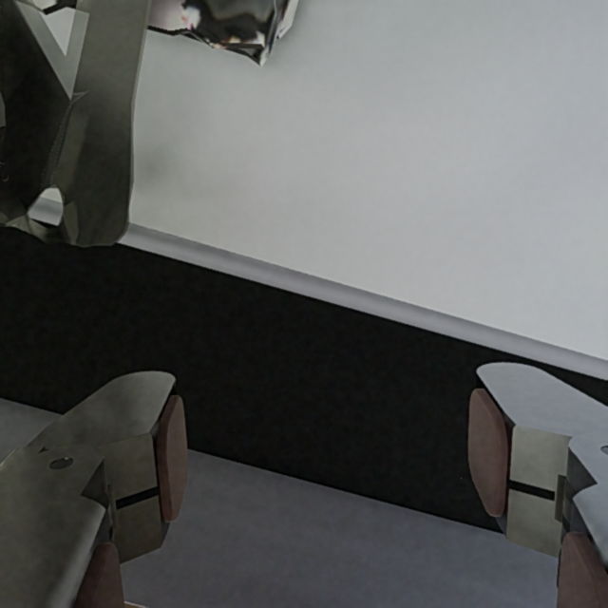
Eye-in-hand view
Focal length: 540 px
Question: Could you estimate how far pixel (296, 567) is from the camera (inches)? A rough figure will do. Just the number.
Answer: 11

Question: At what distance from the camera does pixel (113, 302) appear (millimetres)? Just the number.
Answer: 310

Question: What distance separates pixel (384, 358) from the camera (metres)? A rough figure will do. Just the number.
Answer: 0.32

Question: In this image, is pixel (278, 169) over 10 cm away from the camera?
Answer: yes

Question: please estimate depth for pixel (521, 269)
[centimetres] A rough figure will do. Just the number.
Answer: 30

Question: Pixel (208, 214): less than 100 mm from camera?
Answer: no

